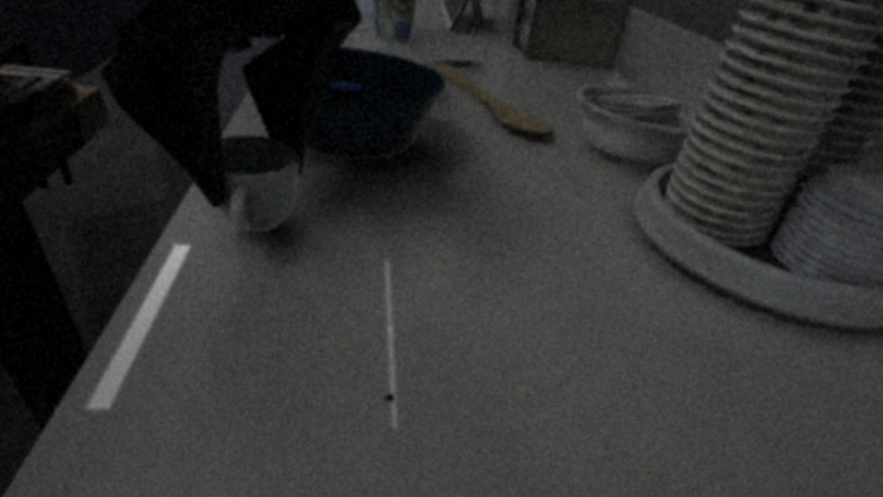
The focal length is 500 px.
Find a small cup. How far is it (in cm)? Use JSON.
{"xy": [255, 167], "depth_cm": 35.4}
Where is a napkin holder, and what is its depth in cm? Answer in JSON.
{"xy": [586, 41], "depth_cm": 91.7}
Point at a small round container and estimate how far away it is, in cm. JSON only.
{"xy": [643, 104], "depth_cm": 60.9}
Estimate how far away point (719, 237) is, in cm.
39.9
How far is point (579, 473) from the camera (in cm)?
23.0
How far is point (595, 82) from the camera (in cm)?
85.3
